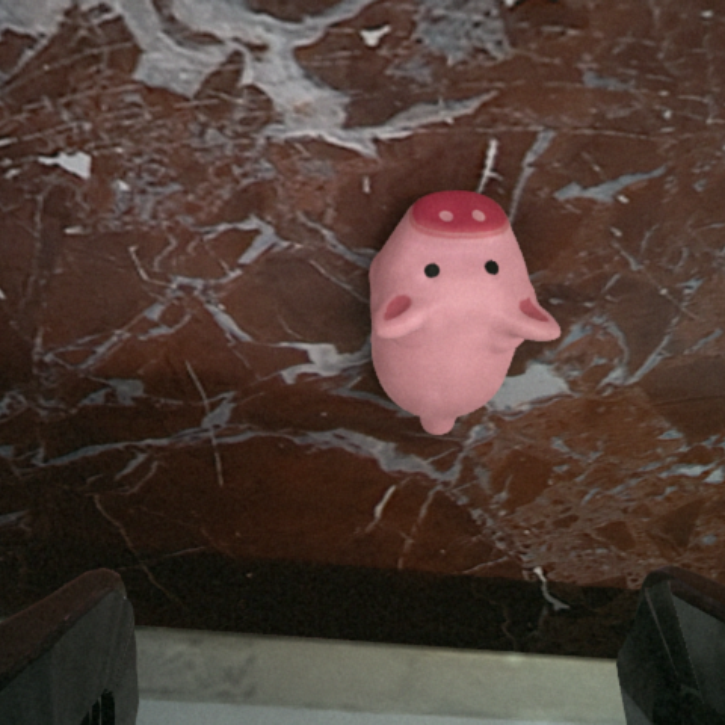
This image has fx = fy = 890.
how should the end effector move to reach the pink toy pig, relative to itself
In centimetres, please. 2.3 cm right; 2.2 cm up; 8.0 cm forward.
up or down in the cam view to aim at point [314, 639] Down.
Point [314, 639] — depth? In centimetres, please. 19.6 cm.
lateral offset of point [314, 639] from the gripper fingers? In centimetres, please. 0.7 cm left.
